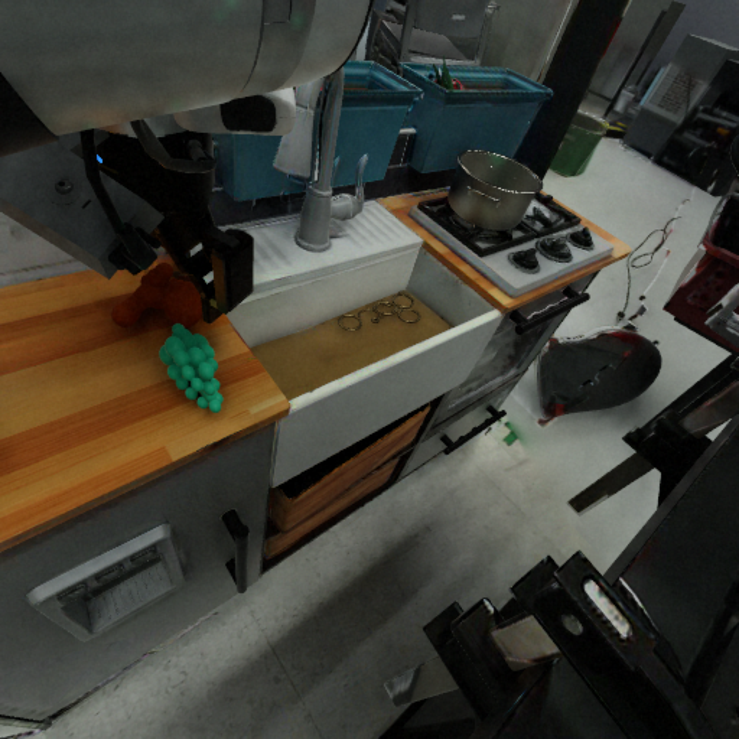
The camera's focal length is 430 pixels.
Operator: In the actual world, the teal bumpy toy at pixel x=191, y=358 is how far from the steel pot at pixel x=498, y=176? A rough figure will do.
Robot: 54 cm.
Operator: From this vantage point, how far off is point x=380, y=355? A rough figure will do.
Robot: 58 cm.
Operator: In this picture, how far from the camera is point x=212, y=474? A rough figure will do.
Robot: 39 cm.
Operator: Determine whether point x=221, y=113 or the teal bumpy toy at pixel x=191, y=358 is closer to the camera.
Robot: Point x=221, y=113.
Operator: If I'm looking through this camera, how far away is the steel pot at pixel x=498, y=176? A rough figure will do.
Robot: 66 cm.
